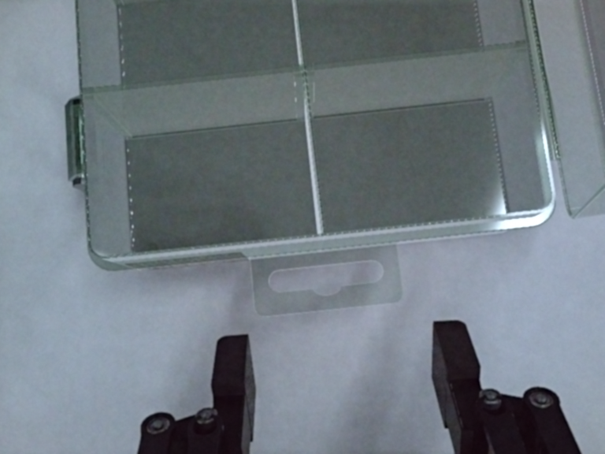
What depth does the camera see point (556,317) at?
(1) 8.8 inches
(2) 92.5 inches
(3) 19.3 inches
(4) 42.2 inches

1

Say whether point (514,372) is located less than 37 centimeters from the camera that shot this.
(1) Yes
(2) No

1

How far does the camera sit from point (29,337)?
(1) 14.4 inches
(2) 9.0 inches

2

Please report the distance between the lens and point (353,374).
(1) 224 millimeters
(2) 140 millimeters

1

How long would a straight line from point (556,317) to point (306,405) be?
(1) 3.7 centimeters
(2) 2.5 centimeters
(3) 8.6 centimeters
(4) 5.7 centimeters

3

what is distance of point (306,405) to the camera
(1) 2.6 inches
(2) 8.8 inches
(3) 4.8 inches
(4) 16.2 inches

2

